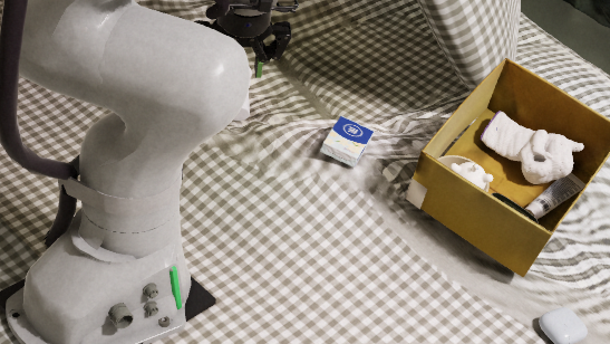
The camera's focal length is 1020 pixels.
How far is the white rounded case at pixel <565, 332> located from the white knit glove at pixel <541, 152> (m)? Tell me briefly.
0.25 metres or so.
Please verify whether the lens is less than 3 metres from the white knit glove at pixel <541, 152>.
yes
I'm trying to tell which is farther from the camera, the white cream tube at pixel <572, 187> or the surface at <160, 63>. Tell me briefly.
It's the white cream tube at pixel <572, 187>.
